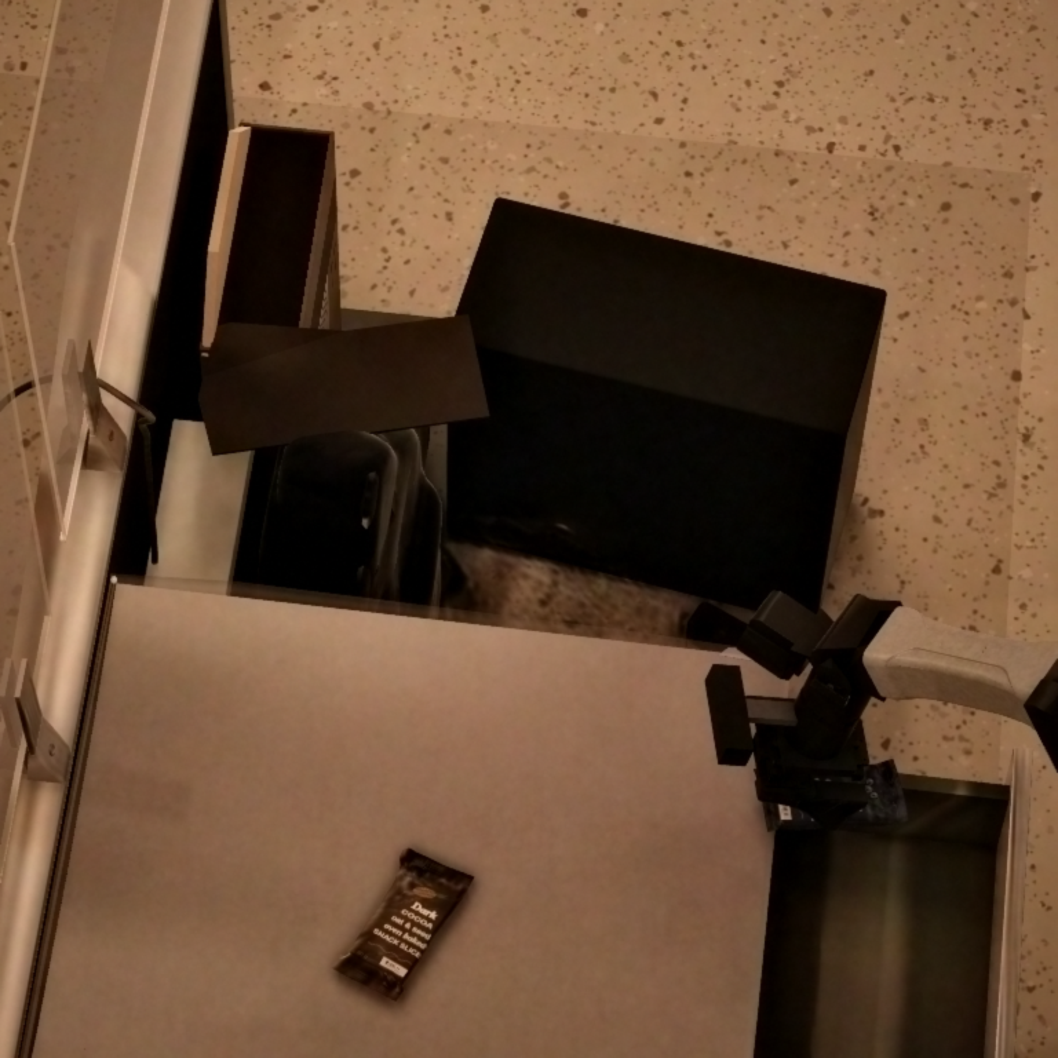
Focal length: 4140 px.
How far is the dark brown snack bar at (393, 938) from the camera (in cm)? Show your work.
Physical size ≈ 13.4 cm
Edge pixels: (365, 986), (439, 863)
Size in the image = sqrt((439 - 365)^2 + (986 - 863)^2) = 144 px
Depth = focal length * physical size / size in the image = 4140 * 13.4 / 144 = 385.2 cm
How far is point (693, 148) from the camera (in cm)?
518.2
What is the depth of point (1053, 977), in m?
4.61
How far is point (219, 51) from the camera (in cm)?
446.9
